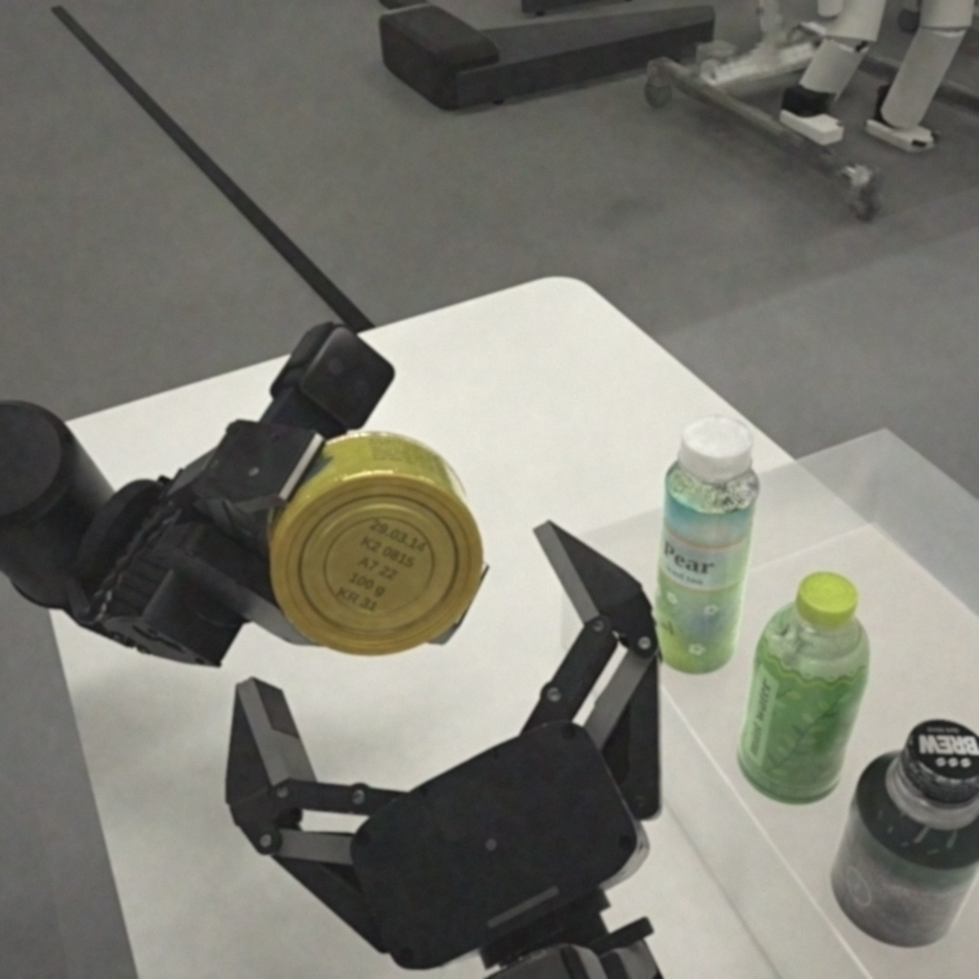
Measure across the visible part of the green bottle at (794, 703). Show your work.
Actual size ≈ 5.9 cm
Opposite edges: (747, 691), (857, 720)
Size in the image = √((857 − 747)² + (720 − 691)²) = 114 px
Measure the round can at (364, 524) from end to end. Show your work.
Actual size ≈ 8.0 cm
Opposite edges: (335, 437), (406, 651)
Size in the image = √((406 − 335)² + (651 − 437)²) = 225 px
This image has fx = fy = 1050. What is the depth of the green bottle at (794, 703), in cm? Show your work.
Depth = focal length × actual size / size in the image = 1050 × 5.9 / 114 = 54.3 cm
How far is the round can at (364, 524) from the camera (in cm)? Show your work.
Depth = focal length × actual size / size in the image = 1050 × 8.0 / 225 = 37.3 cm
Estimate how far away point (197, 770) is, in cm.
65.4
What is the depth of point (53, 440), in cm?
52.0
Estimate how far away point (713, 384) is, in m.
2.26
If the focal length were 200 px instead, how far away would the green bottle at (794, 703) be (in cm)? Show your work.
Depth = focal length × actual size / size in the image = 200 × 5.9 / 114 = 10.4 cm
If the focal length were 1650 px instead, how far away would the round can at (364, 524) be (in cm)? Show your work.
Depth = focal length × actual size / size in the image = 1650 × 8.0 / 225 = 58.7 cm
